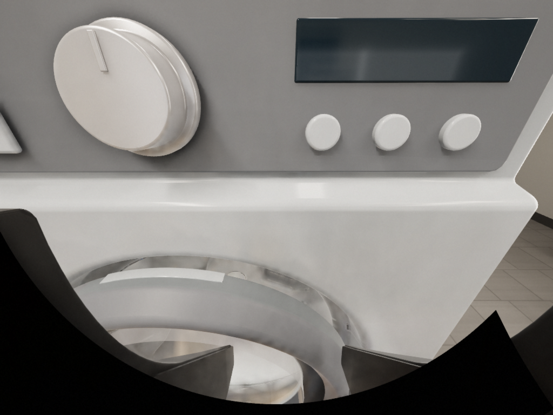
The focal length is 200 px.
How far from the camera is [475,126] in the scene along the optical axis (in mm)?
89

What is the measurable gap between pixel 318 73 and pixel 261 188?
56mm

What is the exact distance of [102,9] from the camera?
0.07 m

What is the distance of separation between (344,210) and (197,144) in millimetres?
78

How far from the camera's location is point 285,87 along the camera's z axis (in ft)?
0.28

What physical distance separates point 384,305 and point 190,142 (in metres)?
0.15

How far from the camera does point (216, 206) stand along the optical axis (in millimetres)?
97

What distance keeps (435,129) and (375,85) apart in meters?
0.04

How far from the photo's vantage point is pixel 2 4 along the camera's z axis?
0.240ft

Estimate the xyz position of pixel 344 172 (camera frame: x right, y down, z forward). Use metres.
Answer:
(0.036, -0.018, 0.106)

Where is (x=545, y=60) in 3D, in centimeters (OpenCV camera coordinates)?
(10.9, -5.9, 8.1)

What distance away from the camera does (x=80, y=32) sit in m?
0.06

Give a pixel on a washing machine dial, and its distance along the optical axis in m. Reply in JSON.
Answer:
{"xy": [147, 100], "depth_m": 0.071}

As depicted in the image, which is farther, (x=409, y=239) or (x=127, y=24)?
(x=409, y=239)

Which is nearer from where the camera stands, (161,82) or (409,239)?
(161,82)

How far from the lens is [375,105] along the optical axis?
0.291 feet

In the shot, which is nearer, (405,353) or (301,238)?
(301,238)

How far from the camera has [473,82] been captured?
0.278 feet
